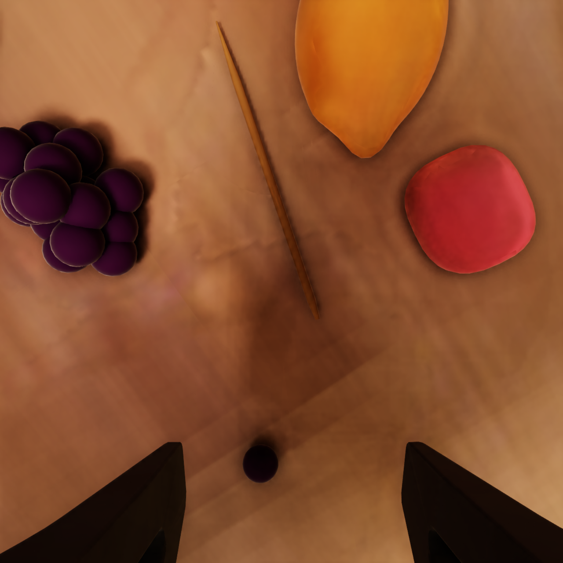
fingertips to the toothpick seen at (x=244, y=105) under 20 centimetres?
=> Yes.
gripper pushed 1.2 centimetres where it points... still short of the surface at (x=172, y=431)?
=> Yes.
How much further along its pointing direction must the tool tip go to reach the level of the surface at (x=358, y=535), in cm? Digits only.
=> 2.3
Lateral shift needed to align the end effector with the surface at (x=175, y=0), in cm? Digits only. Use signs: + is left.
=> +2.7
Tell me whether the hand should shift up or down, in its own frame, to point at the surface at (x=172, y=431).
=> down
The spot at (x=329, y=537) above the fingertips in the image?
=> No.
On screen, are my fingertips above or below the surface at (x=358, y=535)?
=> Above.
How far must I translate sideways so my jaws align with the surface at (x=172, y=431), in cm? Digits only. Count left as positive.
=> +3.1
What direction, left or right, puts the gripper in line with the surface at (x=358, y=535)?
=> right
